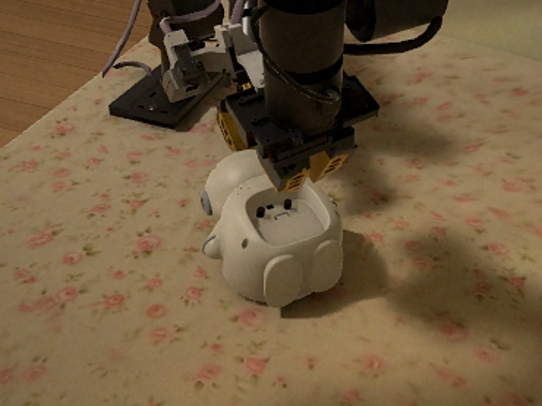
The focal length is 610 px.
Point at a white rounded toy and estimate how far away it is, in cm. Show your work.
Pixel: (233, 179)
Edges: (200, 196), (341, 272)
Span in pixels = sqrt((341 - 200)^2 + (272 - 196)^2) = 160 px
Physical span: about 16.6 cm
Distance from the camera = focal length * physical span / span in pixels = 610 * 16.6 / 160 = 63.3 cm
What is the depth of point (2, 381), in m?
0.498
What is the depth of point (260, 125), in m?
0.451
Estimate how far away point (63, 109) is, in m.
0.843
